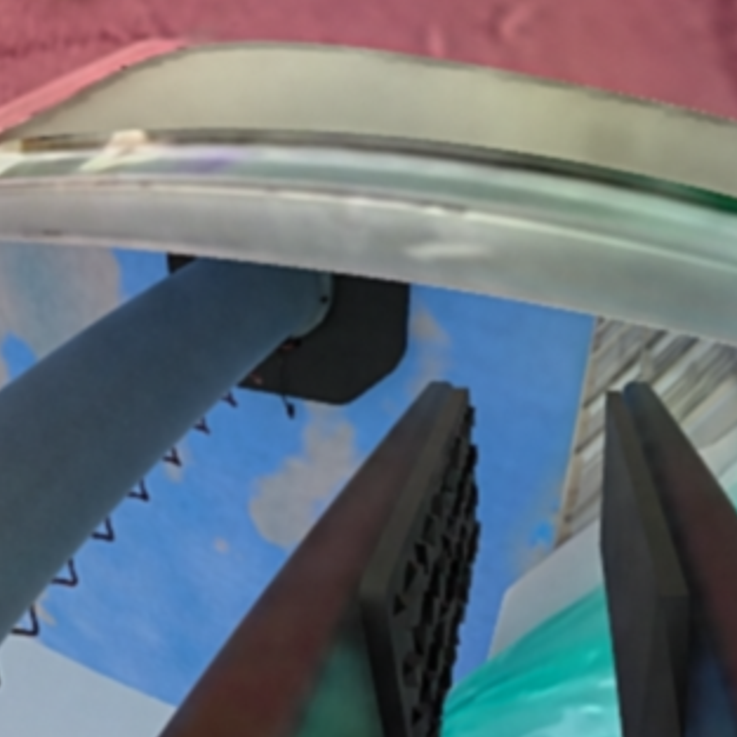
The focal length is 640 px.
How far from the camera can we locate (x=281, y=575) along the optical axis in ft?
0.143

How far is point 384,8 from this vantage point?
0.114 metres

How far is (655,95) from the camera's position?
0.102 meters

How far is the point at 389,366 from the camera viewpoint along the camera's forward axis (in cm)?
103.3

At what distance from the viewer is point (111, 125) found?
0.501ft

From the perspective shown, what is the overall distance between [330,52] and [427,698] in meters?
0.122

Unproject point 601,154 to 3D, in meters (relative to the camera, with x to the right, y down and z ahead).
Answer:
(0.043, -0.043, 0.114)

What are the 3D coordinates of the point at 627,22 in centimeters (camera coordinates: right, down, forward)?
(4.3, -6.5, 9.8)

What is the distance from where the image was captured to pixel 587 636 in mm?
249

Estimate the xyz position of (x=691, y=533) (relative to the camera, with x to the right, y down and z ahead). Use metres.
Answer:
(0.024, 0.012, 0.042)

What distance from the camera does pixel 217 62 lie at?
0.443ft

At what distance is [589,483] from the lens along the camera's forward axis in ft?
1.570

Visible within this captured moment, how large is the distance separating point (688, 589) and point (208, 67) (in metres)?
0.144

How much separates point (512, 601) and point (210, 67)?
369mm

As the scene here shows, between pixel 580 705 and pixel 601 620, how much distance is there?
3.9 centimetres

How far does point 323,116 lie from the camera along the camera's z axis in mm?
132
